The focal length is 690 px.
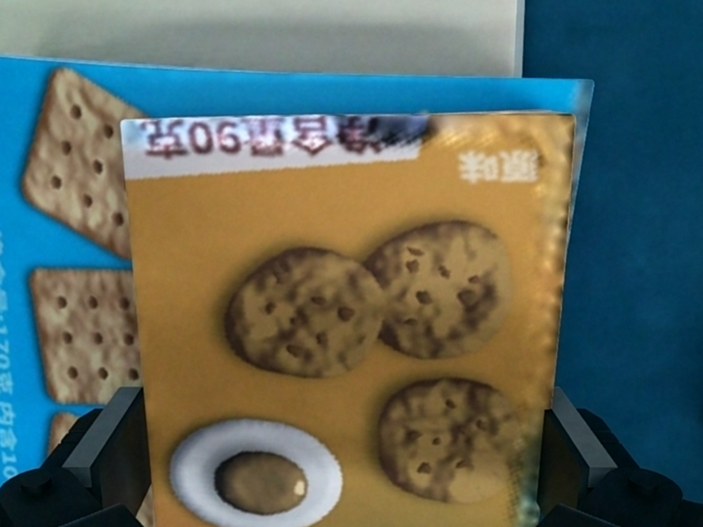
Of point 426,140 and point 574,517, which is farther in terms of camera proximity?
point 426,140

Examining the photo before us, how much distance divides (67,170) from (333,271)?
0.212 feet

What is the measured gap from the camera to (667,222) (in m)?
0.212

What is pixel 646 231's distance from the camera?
0.213 metres

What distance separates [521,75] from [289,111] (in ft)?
0.275

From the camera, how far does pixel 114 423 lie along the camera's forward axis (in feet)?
0.450

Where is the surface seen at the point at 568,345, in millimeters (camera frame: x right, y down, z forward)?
(69, 26, 222)

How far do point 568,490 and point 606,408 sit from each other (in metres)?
0.107

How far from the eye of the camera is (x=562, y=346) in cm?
22.2

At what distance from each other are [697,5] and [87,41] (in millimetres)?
171

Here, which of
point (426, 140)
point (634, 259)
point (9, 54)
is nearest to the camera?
point (426, 140)

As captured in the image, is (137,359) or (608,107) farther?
(608,107)

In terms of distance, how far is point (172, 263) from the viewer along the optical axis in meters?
0.135

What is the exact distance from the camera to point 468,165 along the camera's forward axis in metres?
0.131

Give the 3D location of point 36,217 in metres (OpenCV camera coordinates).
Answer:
(-0.070, -0.010, 0.154)

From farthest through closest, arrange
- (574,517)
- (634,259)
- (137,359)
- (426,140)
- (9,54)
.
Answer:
(634,259)
(9,54)
(137,359)
(426,140)
(574,517)

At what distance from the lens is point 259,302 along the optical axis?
5.42 inches

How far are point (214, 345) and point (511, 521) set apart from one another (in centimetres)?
7.5

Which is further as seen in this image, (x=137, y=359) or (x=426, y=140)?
(x=137, y=359)

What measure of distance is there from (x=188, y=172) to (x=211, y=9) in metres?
0.078

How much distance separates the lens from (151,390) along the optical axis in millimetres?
143

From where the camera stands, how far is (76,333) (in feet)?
0.527

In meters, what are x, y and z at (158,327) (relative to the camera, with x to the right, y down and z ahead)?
(-0.039, 0.013, 0.139)
